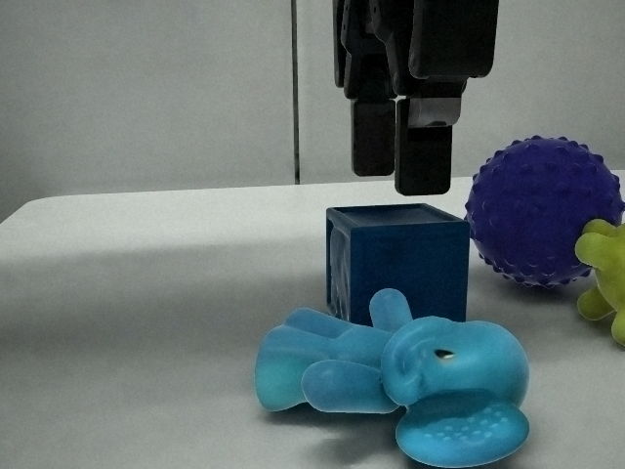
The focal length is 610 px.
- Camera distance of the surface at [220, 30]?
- 726 mm.
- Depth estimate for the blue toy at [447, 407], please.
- 185 mm.
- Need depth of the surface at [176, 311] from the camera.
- 322 mm.
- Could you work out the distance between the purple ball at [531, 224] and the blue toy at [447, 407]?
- 160 mm.
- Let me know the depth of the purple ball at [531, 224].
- 315 mm.
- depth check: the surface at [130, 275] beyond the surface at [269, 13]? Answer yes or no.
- No.
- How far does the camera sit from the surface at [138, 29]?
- 704 mm.
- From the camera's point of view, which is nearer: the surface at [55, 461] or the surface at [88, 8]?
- The surface at [55, 461].
